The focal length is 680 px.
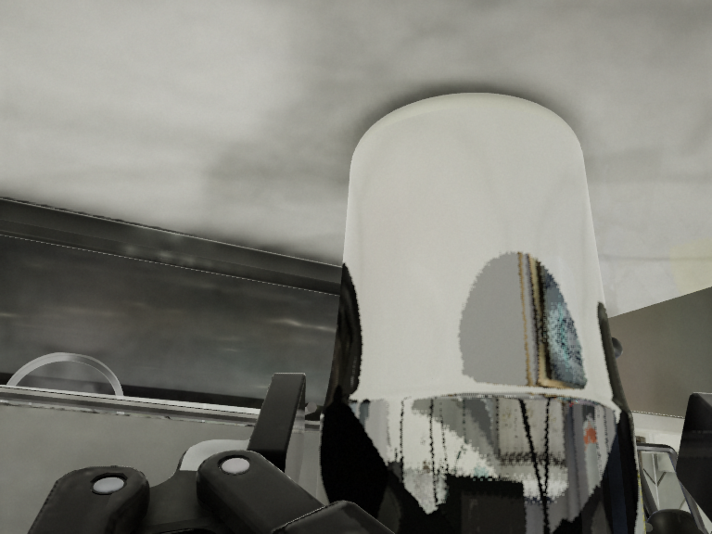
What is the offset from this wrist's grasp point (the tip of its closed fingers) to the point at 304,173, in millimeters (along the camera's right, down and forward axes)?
(-45, -58, 27)

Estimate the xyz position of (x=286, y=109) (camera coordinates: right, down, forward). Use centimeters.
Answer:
(-1.7, -3.8, 16.4)

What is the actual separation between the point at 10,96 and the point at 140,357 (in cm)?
25.1

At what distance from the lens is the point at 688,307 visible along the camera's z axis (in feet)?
2.570

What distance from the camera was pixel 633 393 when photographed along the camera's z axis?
0.709m

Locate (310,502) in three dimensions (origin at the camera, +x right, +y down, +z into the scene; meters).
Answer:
(-0.007, 0.034, 0.099)

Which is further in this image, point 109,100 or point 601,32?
point 109,100

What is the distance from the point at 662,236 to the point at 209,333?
8.19 inches

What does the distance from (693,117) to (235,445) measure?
5.04 inches

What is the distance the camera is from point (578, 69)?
5.77 inches

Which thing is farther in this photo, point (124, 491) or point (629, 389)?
point (629, 389)

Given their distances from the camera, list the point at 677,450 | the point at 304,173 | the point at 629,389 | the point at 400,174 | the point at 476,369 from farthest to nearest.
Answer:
the point at 677,450
the point at 629,389
the point at 304,173
the point at 400,174
the point at 476,369

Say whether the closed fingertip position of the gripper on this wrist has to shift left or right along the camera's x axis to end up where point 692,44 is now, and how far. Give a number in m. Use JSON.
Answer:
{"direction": "right", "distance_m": 0.037}

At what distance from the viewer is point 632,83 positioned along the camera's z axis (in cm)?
15.1

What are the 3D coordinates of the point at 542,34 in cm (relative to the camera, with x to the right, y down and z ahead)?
(3.7, -4.6, 13.6)

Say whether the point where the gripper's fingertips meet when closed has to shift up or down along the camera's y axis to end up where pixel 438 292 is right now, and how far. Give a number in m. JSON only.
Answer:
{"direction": "up", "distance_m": 0.027}

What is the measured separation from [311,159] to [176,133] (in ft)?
0.118

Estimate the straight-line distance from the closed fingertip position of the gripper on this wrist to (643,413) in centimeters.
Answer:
61.4

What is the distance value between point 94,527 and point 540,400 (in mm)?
75

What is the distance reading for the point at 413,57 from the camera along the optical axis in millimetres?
144

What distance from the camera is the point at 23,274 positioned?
25.9cm

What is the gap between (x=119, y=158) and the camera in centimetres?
18.9

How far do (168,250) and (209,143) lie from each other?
61 mm

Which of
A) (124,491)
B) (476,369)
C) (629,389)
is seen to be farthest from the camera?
(629,389)

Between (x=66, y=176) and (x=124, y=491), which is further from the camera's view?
(x=66, y=176)

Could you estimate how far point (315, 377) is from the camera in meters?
0.435

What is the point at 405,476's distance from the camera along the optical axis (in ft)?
0.398
